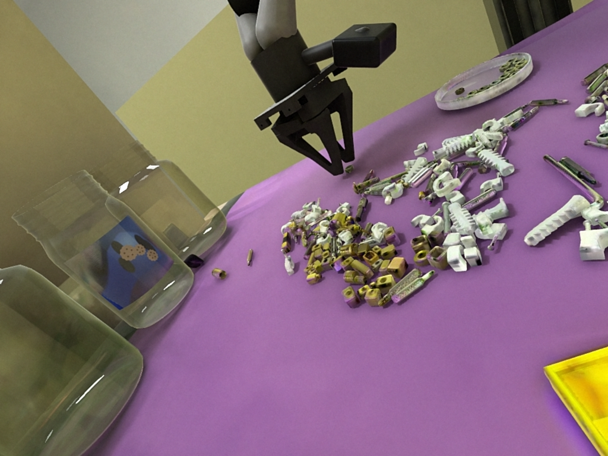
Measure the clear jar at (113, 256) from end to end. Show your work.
True size: about 16.0 cm
Endpoints: (46, 190), (169, 312)
Size in the image = sqrt((169 - 46)^2 + (312 - 190)^2) = 173 px
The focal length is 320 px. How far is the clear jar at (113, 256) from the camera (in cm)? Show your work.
Depth = focal length * true size / size in the image = 320 * 16.0 / 173 = 29.6 cm
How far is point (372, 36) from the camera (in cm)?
24.6
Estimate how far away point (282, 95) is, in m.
0.317
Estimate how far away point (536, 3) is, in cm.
53.5
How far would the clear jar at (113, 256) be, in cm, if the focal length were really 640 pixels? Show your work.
Depth = focal length * true size / size in the image = 640 * 16.0 / 173 = 59.2 cm
